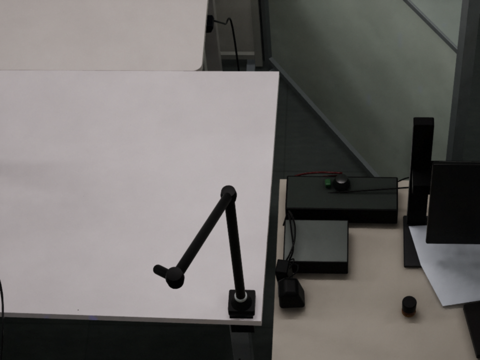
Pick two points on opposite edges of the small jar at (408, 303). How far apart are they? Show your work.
Physical size ≈ 5.9 cm
Endpoints: (408, 317), (409, 295)
Apparent size = √((409 - 408)² + (317 - 295)²) = 22 px
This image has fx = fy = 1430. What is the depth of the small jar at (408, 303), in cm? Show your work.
Distance = focal length · physical size / apparent size = 1430 · 5.9 / 22 = 383.5 cm
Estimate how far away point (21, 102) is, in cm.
412.5
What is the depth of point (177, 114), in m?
4.069
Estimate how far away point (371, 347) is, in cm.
365.5
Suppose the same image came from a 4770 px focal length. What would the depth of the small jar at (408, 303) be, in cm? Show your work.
Distance = focal length · physical size / apparent size = 4770 · 5.9 / 22 = 1279.2 cm
